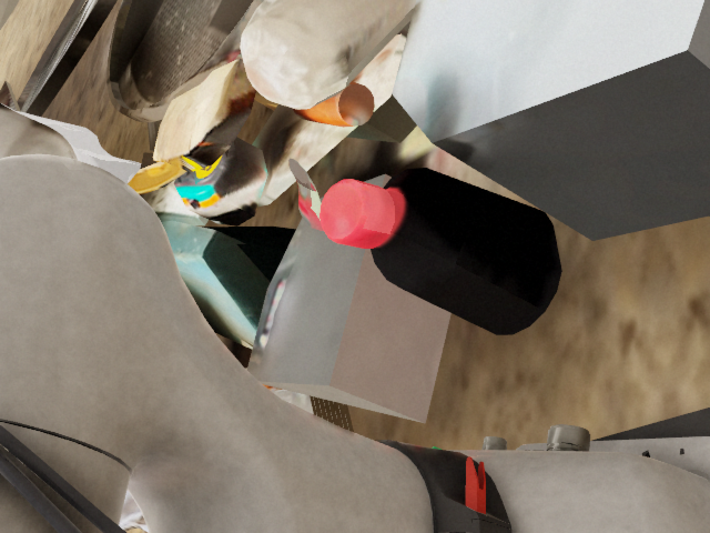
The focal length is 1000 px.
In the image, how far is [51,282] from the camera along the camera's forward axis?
37.8cm

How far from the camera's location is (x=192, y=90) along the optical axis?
2.658ft

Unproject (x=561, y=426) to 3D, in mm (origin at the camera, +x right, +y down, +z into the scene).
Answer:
(112, 87, 541)

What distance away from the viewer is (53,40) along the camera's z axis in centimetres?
136.4

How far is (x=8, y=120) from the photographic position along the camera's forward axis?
0.86 m

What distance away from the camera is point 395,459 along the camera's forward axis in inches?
19.19

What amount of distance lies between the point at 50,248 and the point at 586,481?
0.28m

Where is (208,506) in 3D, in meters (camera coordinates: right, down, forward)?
(-0.063, 0.103, 0.428)

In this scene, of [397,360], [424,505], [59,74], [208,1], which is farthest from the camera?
[59,74]

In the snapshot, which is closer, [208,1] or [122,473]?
[122,473]

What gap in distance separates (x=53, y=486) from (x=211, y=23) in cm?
60.5

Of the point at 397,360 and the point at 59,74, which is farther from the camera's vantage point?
the point at 59,74

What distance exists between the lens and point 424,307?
73.3 centimetres

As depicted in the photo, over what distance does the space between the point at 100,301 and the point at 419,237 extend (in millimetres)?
274

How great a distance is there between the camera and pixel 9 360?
0.36 m

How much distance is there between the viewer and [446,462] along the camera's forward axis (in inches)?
19.75

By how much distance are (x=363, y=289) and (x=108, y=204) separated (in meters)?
0.32
